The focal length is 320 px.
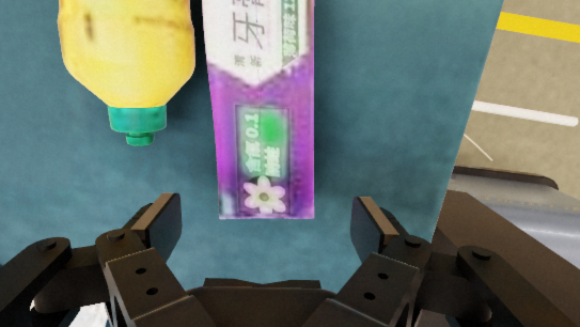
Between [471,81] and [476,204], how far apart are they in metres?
0.426

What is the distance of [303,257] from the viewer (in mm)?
231

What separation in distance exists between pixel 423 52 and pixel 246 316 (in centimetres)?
18.0

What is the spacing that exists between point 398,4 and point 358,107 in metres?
0.061

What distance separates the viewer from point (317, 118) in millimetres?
202

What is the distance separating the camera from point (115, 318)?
81 mm

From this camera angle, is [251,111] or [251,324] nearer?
[251,324]

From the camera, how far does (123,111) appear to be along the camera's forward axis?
0.495 feet

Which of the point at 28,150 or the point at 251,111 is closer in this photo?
the point at 251,111

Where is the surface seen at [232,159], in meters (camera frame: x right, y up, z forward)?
(-0.031, 0.002, 0.166)

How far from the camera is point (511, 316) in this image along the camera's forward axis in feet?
0.255

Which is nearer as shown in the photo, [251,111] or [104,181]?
[251,111]

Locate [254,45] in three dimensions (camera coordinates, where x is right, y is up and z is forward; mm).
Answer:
(-17, 56, 150)

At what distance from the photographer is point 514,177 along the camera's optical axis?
826 mm

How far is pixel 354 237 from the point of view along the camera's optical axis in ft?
0.479

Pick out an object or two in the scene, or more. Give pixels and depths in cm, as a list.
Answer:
- purple toothpaste box (273, 158): 16.7 cm

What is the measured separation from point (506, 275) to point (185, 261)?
197mm

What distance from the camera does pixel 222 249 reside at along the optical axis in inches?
8.95
